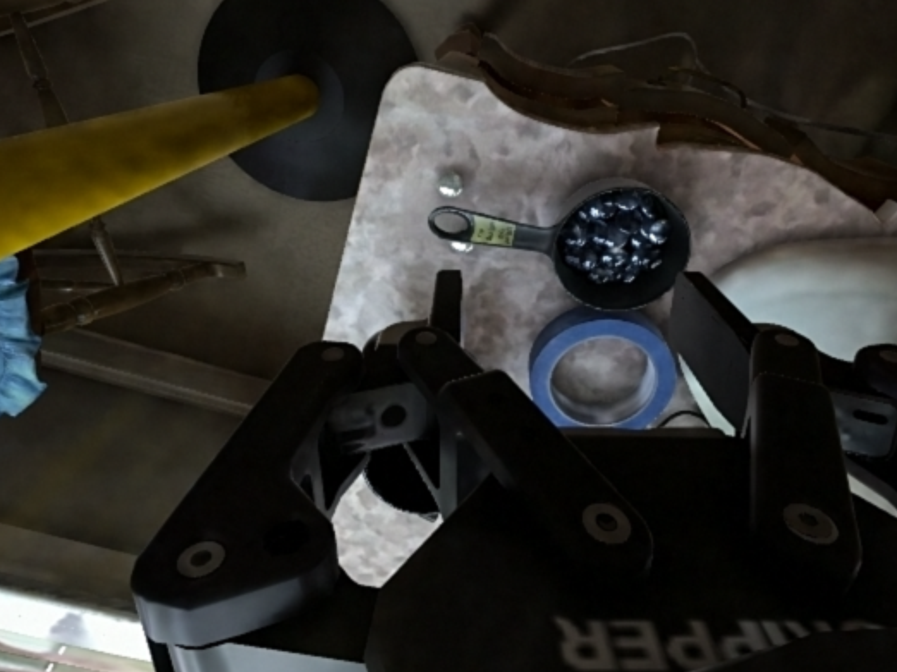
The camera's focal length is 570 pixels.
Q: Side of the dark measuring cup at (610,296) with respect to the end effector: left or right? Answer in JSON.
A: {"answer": "right"}
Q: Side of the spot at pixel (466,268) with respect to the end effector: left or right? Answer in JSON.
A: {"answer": "left"}
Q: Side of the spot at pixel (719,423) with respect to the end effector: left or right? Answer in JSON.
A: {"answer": "right"}
